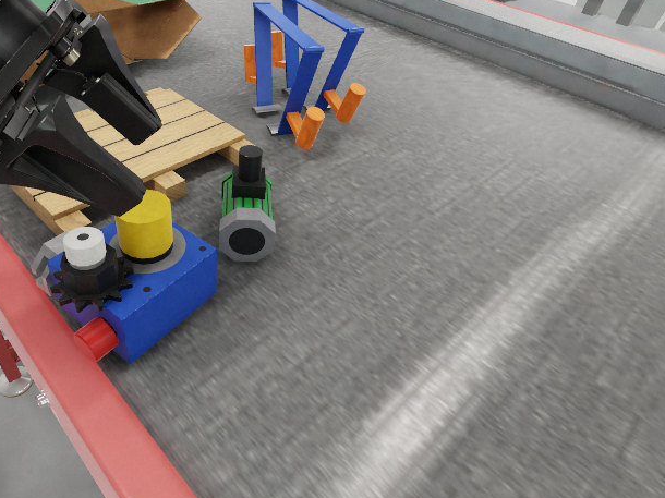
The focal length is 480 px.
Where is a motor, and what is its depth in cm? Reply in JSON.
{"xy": [242, 186], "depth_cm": 44.8}
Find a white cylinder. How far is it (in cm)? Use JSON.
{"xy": [80, 249], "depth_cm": 31.6}
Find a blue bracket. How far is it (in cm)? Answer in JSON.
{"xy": [343, 53], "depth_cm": 62.4}
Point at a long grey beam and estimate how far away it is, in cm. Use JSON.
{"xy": [588, 57], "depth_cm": 79.9}
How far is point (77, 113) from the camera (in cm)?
60.4
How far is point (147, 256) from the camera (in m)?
0.368
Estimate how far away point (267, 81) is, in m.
0.685
